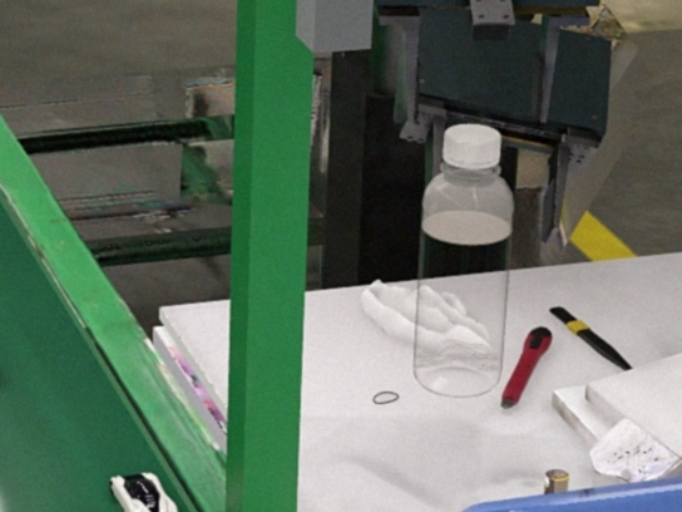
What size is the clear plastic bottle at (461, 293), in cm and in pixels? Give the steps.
Physical size: about 16.5 cm
Edge pixels: (454, 397), (470, 169)
Size in pixels = sqrt((470 - 454)^2 + (397 - 169)^2) = 229 px
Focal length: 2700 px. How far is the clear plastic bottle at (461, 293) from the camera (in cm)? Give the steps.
Distance = focal length * physical size / size in pixels = 2700 * 16.5 / 229 = 194.5 cm
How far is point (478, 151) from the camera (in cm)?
182.1
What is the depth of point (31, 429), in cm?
190.2
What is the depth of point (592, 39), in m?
2.00
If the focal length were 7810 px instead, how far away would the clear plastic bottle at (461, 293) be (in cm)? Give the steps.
Distance = focal length * physical size / size in pixels = 7810 * 16.5 / 229 = 562.7 cm
